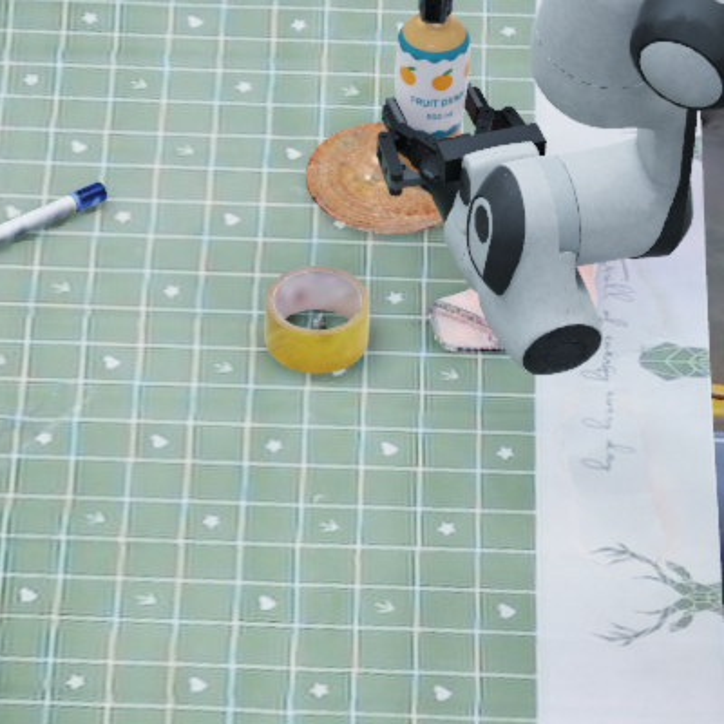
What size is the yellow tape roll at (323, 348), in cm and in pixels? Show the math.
Physical span ≈ 8.9 cm
Opposite edges: (266, 319), (368, 319)
Span in the image = 368 − 266 = 102 px
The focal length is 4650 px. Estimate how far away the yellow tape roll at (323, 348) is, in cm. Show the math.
Depth = focal length × physical span ÷ span in the image = 4650 × 8.9 ÷ 102 = 405.7 cm
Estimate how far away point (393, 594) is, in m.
3.878
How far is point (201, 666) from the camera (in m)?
3.820
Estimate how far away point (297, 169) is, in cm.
427.8
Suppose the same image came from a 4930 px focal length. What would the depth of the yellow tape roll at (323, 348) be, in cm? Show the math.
Depth = focal length × physical span ÷ span in the image = 4930 × 8.9 ÷ 102 = 430.2 cm
